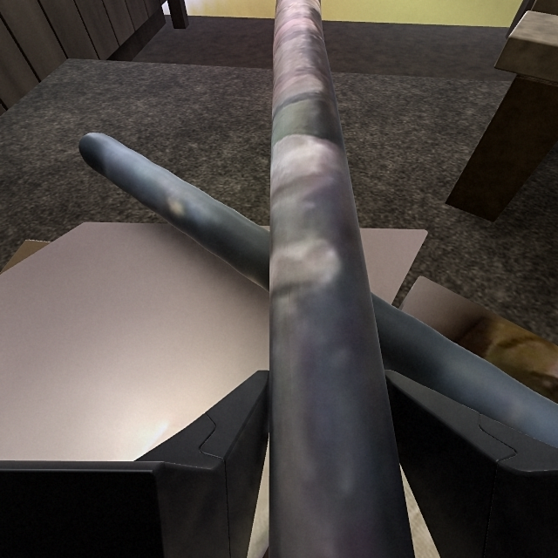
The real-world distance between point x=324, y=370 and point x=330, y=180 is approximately 7.4 cm.
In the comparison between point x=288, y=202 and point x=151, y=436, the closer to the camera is point x=288, y=202.
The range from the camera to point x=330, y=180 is 12.2 cm.
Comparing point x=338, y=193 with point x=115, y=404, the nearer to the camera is point x=338, y=193.
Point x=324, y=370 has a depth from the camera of 8.2 cm.
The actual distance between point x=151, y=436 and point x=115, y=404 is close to 3.3 cm.
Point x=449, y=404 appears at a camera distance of 7.4 cm.
